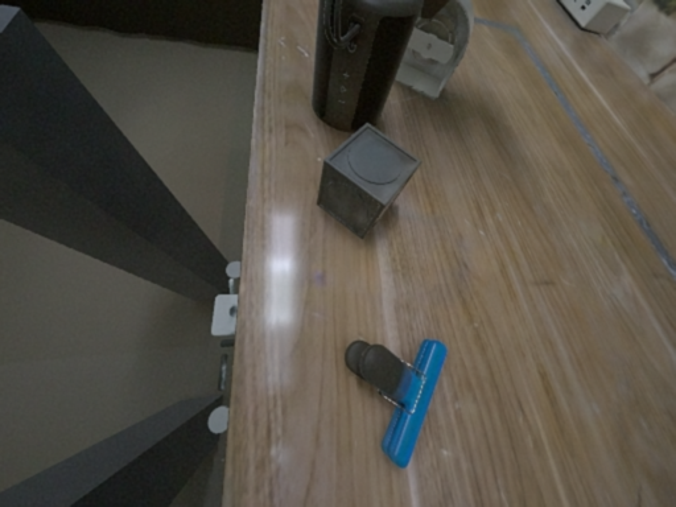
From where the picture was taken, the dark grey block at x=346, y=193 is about 163 millimetres away.
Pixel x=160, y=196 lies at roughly 461 millimetres from the camera.
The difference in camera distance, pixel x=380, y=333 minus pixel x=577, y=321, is -37 millimetres.
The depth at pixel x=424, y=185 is 234 millimetres.
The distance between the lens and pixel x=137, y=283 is 924 millimetres.
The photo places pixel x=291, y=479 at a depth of 129 millimetres.
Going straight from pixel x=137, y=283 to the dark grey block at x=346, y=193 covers 1146 millimetres.
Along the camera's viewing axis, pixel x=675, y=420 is 187 millimetres out.
